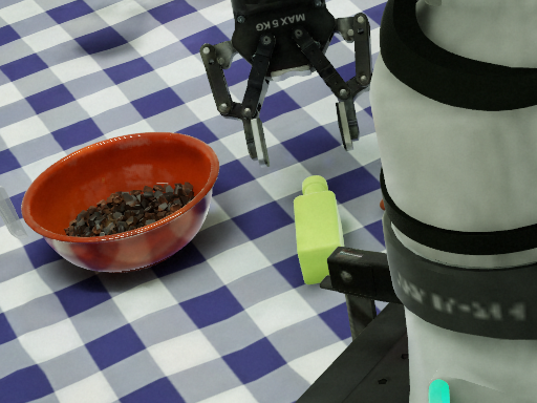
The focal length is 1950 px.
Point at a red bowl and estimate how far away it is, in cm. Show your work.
Position in the image: (48, 192)
Opposite edges: (30, 227), (215, 181)
Size in the image = sqrt((215 - 30)^2 + (227 - 181)^2) = 191 px
True size: about 15.1 cm
Distance from the camera = focal length * true size / size in the image = 1950 * 15.1 / 191 = 154.2 cm
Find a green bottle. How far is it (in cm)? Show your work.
Position in the image: (316, 214)
Opposite edges: (295, 231), (341, 227)
Size in the image = sqrt((341 - 295)^2 + (231 - 227)^2) = 46 px
True size: about 3.6 cm
Distance from the camera = focal length * true size / size in the image = 1950 * 3.6 / 46 = 152.6 cm
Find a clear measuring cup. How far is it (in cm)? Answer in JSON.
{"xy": [12, 214], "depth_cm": 157.3}
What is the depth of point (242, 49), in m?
1.549
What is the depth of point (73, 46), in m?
1.949
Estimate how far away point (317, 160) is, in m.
1.659
